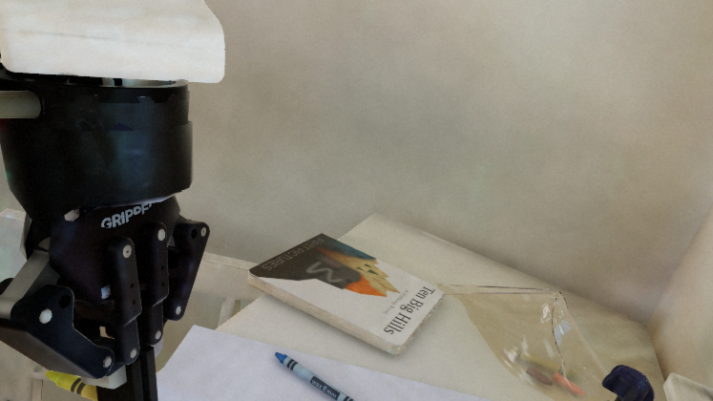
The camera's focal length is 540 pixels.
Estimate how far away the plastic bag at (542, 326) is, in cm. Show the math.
Actual size ≈ 9.4 cm
Edges: (501, 362), (567, 306)
Size in the image = √((567 - 501)² + (362 - 306)²) = 87 px
Distance from the camera = focal length × actual size / size in the image = 540 × 9.4 / 87 = 58.3 cm
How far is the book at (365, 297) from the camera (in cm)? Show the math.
Actual size ≈ 18.3 cm
Edges: (278, 254), (421, 325)
Size in the image = √((421 - 278)² + (325 - 254)²) = 160 px
Distance from the camera = focal length × actual size / size in the image = 540 × 18.3 / 160 = 61.8 cm
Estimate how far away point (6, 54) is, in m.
0.155
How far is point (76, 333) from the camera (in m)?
0.231
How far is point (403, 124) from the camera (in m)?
0.835
